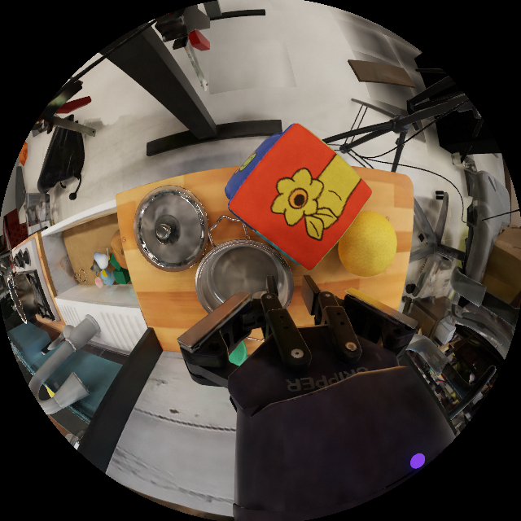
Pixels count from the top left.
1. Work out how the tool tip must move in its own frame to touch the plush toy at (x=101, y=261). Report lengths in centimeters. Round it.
left: 33 cm, down: 1 cm and forward: 10 cm
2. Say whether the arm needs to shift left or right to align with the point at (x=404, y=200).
right
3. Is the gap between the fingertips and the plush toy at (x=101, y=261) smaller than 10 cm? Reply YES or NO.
NO
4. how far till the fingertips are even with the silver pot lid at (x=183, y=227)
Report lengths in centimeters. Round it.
3 cm
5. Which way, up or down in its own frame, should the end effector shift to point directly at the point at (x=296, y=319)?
down
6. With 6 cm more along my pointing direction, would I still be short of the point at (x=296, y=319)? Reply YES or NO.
NO
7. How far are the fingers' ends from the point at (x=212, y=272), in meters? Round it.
0.09 m
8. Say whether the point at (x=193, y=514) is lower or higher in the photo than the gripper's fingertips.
lower
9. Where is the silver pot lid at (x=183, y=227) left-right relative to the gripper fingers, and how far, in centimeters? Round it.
left: 11 cm
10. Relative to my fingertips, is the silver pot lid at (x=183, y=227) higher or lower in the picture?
higher
